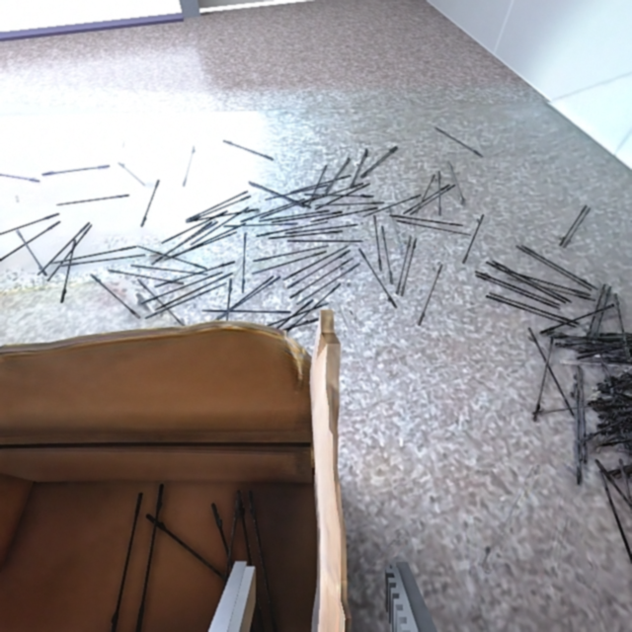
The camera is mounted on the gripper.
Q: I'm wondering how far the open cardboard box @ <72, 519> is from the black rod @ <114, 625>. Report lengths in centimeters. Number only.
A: 10.3
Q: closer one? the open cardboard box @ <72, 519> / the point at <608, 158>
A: open cardboard box @ <72, 519>
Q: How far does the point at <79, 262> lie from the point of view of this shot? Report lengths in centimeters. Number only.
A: 54.6
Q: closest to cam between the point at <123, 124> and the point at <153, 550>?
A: point at <153, 550>
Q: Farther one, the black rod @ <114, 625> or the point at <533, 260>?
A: point at <533, 260>
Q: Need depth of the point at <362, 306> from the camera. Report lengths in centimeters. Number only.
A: 50.3
